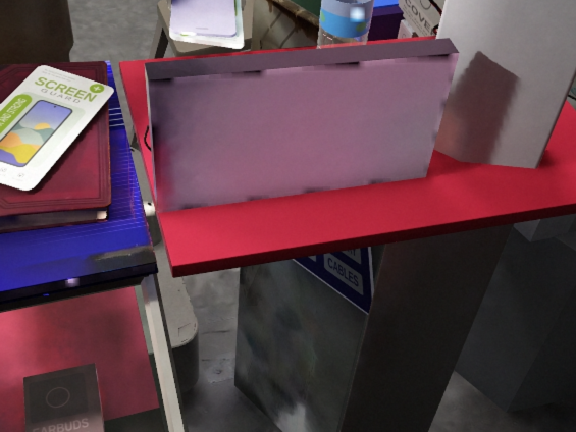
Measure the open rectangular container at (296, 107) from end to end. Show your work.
Real span ≈ 27.8 cm
Opposite edges: (143, 138), (443, 113)
Span in the image = √((443 − 143)² + (138 − 113)²) = 301 px
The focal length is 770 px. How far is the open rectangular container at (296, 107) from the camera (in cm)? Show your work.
Distance from the camera = focal length × real span / span in the image = 770 × 27.8 / 301 = 71.1 cm
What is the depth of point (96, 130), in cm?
74.2
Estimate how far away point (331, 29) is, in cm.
80.6
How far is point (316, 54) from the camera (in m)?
0.660
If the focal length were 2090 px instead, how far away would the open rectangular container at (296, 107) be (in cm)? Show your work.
Distance from the camera = focal length × real span / span in the image = 2090 × 27.8 / 301 = 193.0 cm
